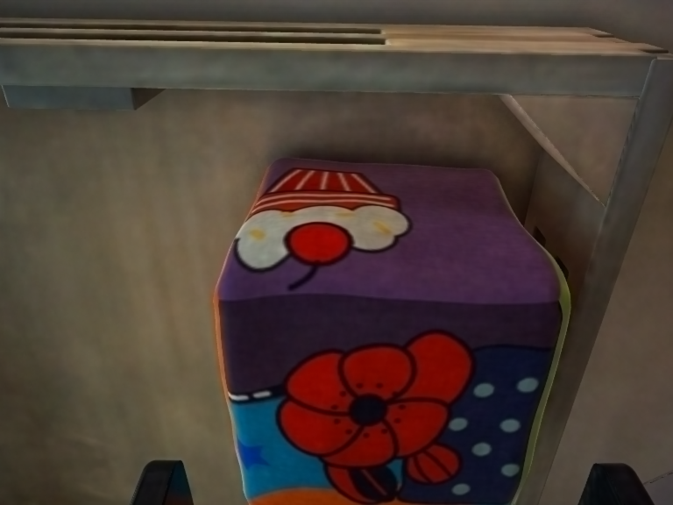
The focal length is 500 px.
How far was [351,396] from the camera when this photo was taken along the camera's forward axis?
0.119 m

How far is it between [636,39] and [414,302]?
0.120m

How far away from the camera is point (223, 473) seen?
25.9cm

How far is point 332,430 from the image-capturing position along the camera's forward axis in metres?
0.124

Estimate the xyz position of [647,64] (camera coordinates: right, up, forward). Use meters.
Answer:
(0.068, 0.041, 0.111)

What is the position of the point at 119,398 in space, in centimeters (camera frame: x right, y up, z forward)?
(-10.0, -6.7, 23.3)

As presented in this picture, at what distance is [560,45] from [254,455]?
12.7cm

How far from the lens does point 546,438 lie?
0.170m

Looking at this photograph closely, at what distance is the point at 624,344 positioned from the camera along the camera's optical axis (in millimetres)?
219

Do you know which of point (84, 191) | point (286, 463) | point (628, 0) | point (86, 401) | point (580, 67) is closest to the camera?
point (580, 67)

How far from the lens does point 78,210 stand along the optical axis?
18.5 cm

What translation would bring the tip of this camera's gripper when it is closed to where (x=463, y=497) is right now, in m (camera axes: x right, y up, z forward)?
(0.024, -0.022, 0.017)

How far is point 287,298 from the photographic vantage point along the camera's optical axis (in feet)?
0.358

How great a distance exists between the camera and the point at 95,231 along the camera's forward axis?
0.190 meters

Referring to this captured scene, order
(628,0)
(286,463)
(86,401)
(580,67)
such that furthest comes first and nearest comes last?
1. (86,401)
2. (628,0)
3. (286,463)
4. (580,67)

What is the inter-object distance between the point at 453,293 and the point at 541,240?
3.38 inches

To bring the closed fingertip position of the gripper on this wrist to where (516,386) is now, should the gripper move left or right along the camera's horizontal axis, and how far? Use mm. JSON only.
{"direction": "right", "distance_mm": 31}

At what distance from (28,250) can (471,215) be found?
0.166 m

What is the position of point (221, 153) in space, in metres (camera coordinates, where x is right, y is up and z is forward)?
(-0.040, 0.034, 0.173)

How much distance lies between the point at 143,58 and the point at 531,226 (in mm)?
134

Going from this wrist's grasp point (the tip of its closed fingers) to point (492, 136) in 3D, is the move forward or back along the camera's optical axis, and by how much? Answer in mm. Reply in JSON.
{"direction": "forward", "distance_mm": 48}

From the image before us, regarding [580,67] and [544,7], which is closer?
[580,67]

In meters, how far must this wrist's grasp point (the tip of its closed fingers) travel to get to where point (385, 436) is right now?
0.005

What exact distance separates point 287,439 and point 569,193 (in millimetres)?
106

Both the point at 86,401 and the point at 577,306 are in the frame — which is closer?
the point at 577,306

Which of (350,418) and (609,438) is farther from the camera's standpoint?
(609,438)

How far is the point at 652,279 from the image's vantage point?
0.662 feet
